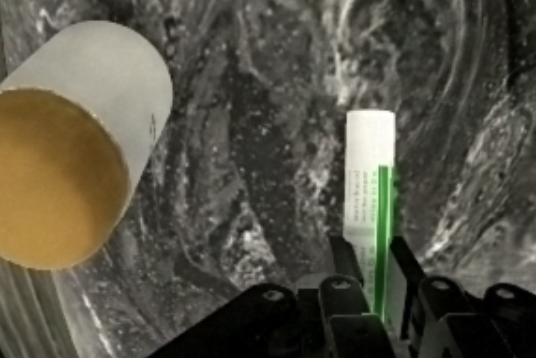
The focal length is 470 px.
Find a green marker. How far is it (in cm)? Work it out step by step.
Location: (377, 192)
Edges: (345, 217), (393, 218)
Size in pixels = √((393 − 345)² + (218 − 217)²) = 48 px
Physical size ≈ 1.7 cm
Depth = focal length × physical size ÷ size in pixels = 470 × 1.7 ÷ 48 = 16.6 cm
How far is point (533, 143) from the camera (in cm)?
27.5
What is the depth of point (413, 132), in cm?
27.3
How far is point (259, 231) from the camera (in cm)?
33.0
